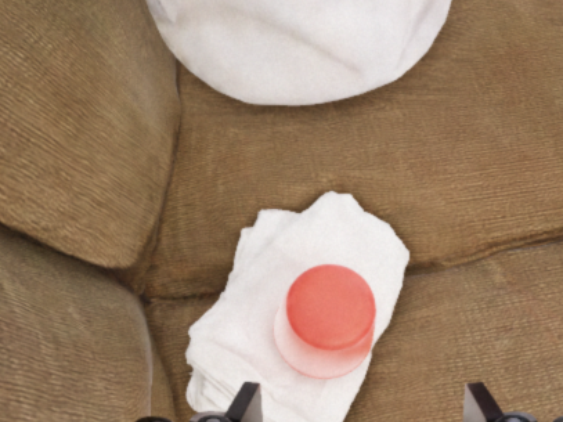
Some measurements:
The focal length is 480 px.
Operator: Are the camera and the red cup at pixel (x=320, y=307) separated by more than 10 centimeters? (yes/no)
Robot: Yes
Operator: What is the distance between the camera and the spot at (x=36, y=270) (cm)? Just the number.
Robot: 32.8
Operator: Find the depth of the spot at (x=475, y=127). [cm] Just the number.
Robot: 44.3
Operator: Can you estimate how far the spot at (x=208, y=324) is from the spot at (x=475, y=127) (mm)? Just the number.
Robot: 313
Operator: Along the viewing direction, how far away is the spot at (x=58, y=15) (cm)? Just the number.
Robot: 34.4
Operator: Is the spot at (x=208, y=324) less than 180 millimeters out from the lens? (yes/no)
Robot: No
